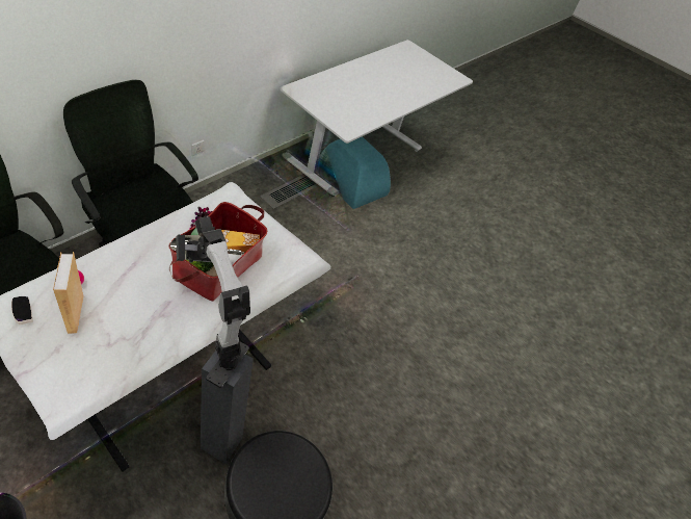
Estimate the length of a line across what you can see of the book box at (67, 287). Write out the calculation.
Real span ≈ 29.5 cm
Edge pixels: (60, 256), (77, 330)
Span in pixels = √((77 - 60)² + (330 - 256)²) = 76 px
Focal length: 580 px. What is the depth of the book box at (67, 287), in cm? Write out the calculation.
Depth = focal length · real span / span in pixels = 580 · 29.5 / 76 = 225.1 cm
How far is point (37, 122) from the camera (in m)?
2.766
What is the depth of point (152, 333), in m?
2.255
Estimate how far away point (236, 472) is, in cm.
243.0
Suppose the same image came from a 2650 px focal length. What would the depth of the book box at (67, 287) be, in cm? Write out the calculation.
Depth = focal length · real span / span in pixels = 2650 · 29.5 / 76 = 1028.6 cm
